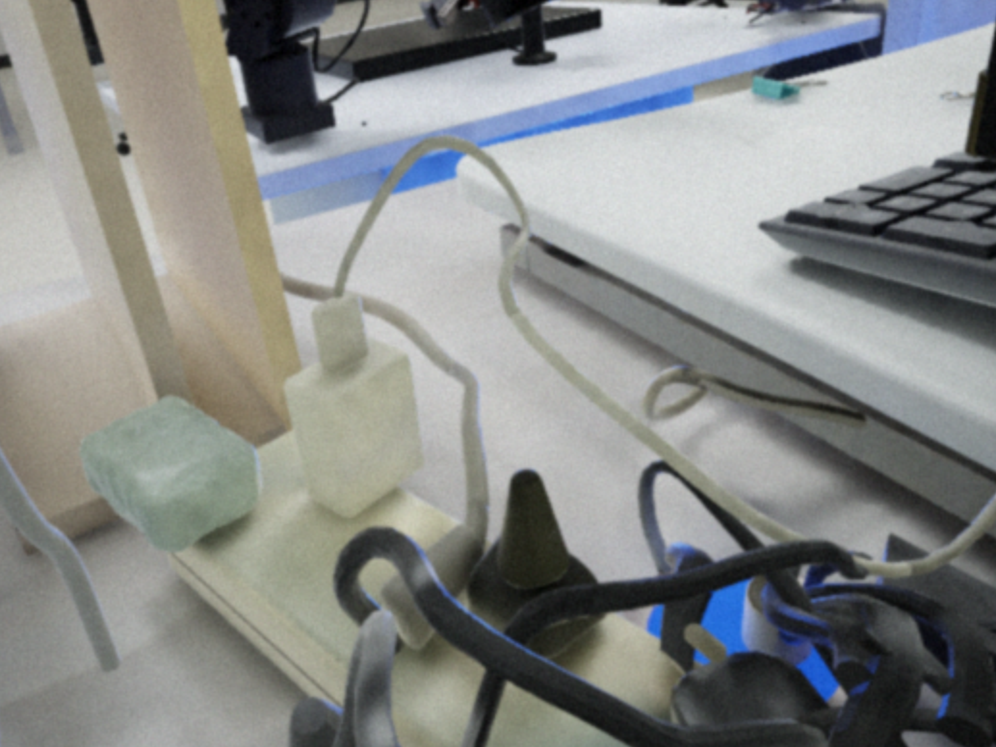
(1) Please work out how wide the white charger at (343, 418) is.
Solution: Best guess: 0.039m.
